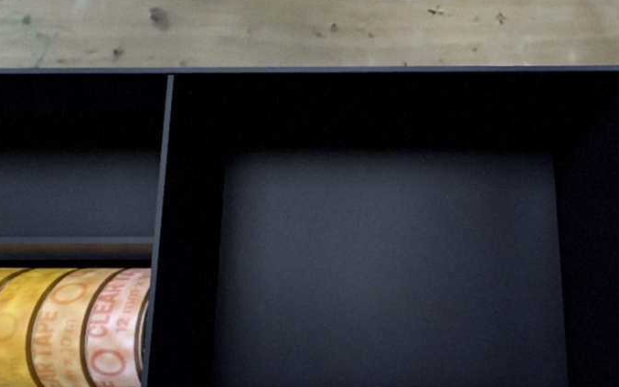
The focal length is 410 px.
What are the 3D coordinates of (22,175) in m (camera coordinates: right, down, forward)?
(-0.095, -0.004, 0.164)

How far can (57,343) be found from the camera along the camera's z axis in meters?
0.104

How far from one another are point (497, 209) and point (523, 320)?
0.037 meters

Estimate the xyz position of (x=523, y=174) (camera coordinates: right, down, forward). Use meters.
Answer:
(0.073, -0.006, 0.131)

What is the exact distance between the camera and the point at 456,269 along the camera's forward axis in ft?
0.415

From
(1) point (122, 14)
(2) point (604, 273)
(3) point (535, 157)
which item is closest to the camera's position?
(2) point (604, 273)

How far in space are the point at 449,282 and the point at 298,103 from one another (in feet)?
0.236

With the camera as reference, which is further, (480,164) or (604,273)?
(480,164)

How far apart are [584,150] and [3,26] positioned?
0.316 m

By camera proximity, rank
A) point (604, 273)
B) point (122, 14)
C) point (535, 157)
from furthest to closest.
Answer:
1. point (122, 14)
2. point (535, 157)
3. point (604, 273)

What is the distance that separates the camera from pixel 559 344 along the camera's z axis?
114mm

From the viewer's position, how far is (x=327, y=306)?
0.131 m

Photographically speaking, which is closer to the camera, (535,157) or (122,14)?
(535,157)

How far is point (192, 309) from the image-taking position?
0.122 m

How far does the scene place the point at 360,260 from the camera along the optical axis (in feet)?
0.438

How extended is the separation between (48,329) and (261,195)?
68mm

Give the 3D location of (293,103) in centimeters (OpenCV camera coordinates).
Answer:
(-0.3, -2.5, 12.6)

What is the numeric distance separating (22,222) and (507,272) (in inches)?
6.41

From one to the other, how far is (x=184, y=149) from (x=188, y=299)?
41mm

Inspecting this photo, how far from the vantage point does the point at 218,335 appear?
0.135 m

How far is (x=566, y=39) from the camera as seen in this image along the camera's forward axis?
222 millimetres

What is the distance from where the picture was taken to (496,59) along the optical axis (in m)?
0.226
